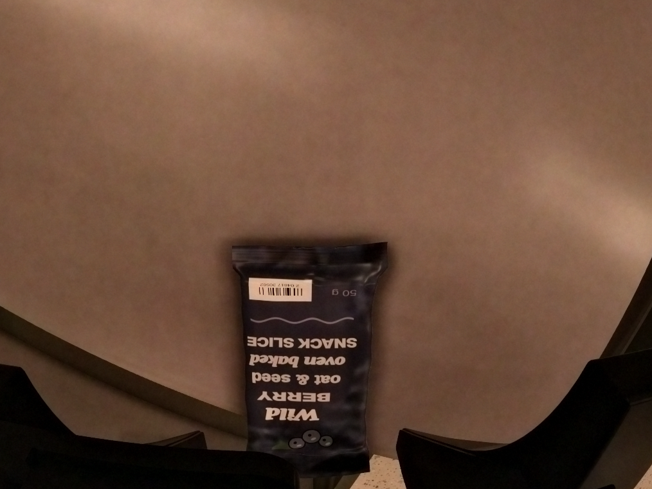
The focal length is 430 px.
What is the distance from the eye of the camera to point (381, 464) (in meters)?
1.291

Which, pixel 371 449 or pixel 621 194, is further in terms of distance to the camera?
pixel 371 449

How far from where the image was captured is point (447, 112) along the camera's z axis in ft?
0.587

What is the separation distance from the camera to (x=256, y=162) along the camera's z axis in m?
0.180

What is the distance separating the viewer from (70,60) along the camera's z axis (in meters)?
0.162

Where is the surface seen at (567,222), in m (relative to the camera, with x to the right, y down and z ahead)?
(0.124, -0.011, 0.195)

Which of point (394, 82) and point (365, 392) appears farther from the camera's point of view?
point (365, 392)

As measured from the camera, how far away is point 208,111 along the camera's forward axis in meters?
0.173

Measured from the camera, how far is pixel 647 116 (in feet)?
0.600

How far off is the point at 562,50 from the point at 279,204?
0.158 meters

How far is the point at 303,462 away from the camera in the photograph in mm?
209

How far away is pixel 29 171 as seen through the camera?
174 mm

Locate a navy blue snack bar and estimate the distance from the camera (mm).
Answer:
(298,380), 193 mm

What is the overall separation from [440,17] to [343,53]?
48 millimetres

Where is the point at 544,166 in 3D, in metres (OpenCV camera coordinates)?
(0.107, -0.038, 0.187)

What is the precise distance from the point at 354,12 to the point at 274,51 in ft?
0.128

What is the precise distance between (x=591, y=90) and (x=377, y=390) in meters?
0.191

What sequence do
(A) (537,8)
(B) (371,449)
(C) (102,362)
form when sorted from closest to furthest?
(A) (537,8) < (B) (371,449) < (C) (102,362)
